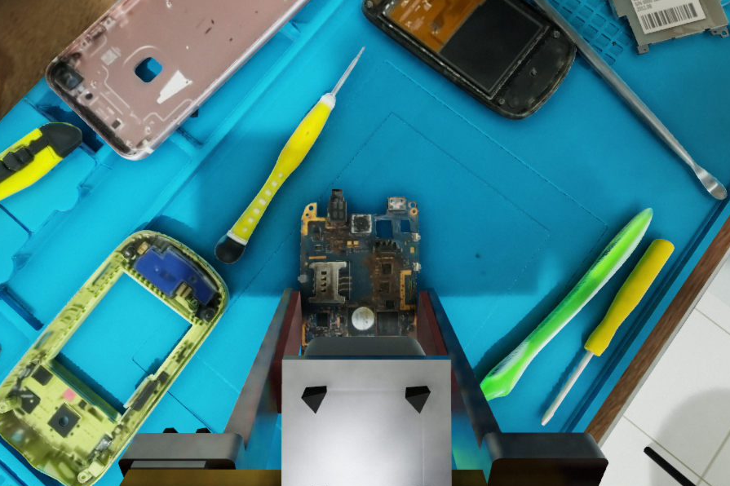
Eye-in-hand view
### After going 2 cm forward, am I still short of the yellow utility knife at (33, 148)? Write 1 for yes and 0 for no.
1

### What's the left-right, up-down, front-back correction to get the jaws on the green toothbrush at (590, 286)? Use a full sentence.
To bring the fingertips to the green toothbrush at (590, 286), the gripper must move 10.4 cm to the right, 0.9 cm up and 0.6 cm forward.

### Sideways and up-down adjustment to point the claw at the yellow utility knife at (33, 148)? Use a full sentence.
Getting the TCP in line with the yellow utility knife at (33, 148) takes 14.9 cm to the left and 6.6 cm up.

